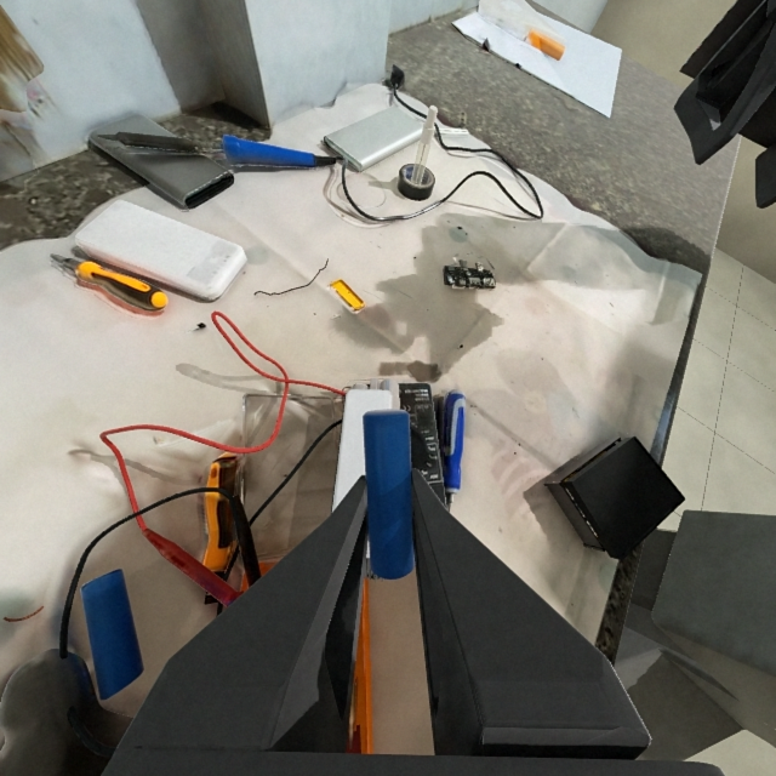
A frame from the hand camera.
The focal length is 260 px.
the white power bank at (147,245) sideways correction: left 231 mm
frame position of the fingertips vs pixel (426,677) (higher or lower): higher
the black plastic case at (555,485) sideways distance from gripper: right 146 mm
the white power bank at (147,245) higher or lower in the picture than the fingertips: higher
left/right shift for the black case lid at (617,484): right 192 mm
